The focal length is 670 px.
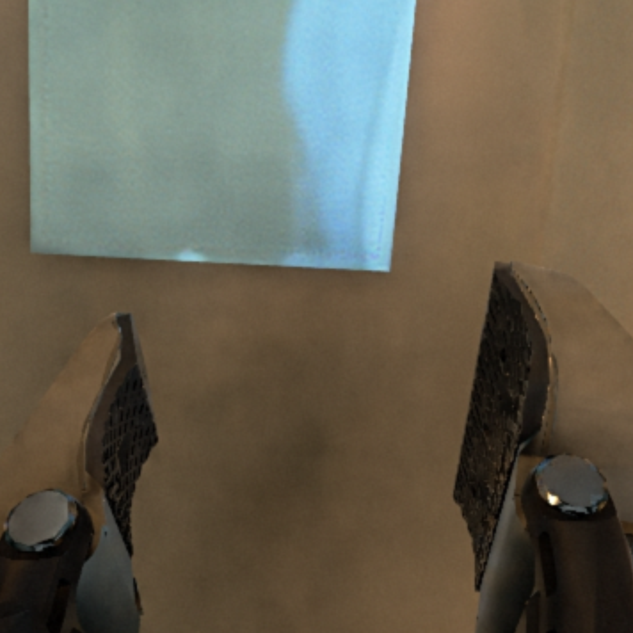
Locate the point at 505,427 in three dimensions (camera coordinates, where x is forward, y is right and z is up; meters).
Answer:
(0.101, 0.029, -0.016)

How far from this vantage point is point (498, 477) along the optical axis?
106 mm

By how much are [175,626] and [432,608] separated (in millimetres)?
82

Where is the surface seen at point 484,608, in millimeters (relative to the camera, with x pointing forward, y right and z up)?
(100, 25, -42)

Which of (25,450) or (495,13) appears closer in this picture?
(25,450)

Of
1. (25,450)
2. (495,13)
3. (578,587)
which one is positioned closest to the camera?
(578,587)

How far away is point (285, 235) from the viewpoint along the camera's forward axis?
0.179 meters

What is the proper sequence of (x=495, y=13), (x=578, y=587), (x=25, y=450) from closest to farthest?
1. (x=578, y=587)
2. (x=25, y=450)
3. (x=495, y=13)

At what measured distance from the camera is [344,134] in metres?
0.171

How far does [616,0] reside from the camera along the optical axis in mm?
168

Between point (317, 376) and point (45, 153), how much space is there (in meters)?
0.093

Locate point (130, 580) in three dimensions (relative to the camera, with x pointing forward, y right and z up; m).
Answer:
(0.103, -0.027, -0.039)

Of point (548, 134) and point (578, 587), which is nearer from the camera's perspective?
point (578, 587)

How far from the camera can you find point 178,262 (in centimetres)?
18.2

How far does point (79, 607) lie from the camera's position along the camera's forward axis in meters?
0.088

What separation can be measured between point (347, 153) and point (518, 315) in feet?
0.308

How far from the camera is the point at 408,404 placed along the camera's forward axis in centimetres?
20.1

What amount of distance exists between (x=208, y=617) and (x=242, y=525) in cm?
3.5

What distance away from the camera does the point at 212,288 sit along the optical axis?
185 millimetres

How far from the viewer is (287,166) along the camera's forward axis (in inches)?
6.81

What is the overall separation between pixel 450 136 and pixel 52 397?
120 mm

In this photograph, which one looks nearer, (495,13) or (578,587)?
(578,587)

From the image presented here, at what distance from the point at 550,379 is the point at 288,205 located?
0.107 m
